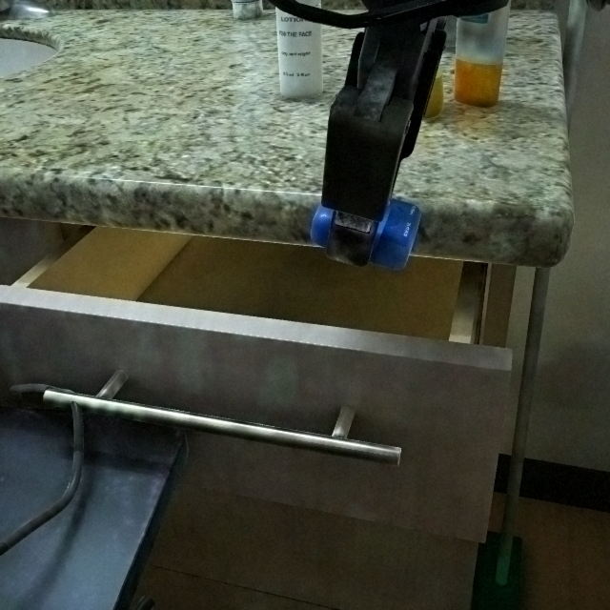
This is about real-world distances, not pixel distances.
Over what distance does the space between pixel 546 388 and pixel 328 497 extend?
798 millimetres

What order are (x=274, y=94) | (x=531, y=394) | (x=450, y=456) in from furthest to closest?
(x=531, y=394)
(x=274, y=94)
(x=450, y=456)

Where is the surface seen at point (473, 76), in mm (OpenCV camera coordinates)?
(128, -173, 517)

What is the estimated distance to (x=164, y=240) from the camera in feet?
2.15

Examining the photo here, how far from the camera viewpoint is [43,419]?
0.42m

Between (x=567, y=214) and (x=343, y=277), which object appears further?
(x=343, y=277)

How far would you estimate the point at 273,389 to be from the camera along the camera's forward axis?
0.38m

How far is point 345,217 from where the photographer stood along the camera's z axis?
0.31 metres

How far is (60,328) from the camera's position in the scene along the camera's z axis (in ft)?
1.33

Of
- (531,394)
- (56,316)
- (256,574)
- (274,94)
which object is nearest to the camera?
(56,316)

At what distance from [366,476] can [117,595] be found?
0.501 feet

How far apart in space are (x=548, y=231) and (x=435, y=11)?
0.681ft

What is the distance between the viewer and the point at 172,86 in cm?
61.8

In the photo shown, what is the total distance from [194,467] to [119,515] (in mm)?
87

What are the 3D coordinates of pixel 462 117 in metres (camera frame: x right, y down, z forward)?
(0.118, -0.140, 0.508)

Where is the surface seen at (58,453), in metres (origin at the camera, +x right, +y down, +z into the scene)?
(-0.144, 0.087, 0.400)

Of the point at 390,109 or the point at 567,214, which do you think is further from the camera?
the point at 567,214

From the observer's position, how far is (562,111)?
1.687ft

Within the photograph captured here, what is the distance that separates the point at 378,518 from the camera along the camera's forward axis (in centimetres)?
41.8

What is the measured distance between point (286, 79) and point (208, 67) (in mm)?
144

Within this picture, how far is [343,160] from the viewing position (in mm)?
259

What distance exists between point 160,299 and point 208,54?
0.27m
